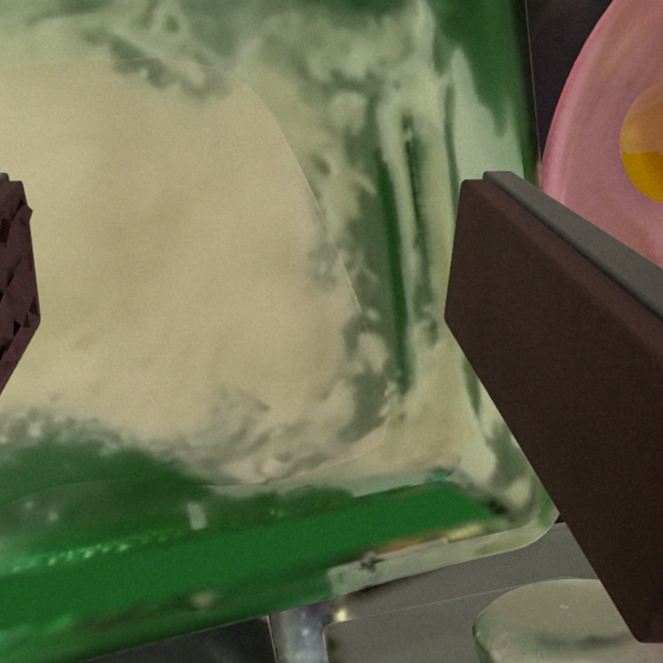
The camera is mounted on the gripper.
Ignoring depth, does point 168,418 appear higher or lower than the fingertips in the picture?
Lower.

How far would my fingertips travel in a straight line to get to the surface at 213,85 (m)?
0.157 m.

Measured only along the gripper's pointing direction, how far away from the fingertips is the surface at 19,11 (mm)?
156 mm.

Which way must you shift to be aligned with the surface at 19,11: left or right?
Left.

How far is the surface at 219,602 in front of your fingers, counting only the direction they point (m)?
0.064 m.

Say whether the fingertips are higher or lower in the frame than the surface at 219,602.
Higher.

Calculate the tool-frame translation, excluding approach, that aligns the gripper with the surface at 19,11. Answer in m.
0.067 m left and 0.022 m up.

